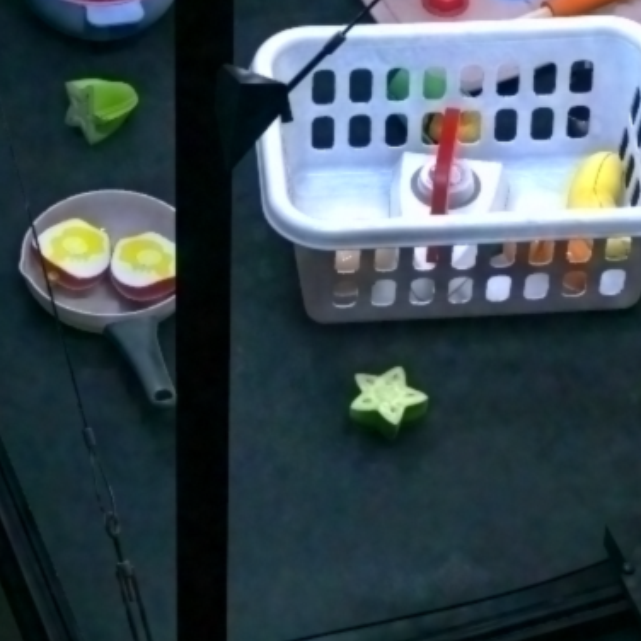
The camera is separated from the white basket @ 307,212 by 233 centimetres.
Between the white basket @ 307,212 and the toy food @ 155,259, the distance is 12 centimetres.
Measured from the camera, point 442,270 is 222 centimetres away.
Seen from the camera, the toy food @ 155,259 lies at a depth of 226 centimetres.
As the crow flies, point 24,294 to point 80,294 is 4 centimetres.
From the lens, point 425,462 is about 218 centimetres away.
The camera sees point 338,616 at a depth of 209 centimetres.
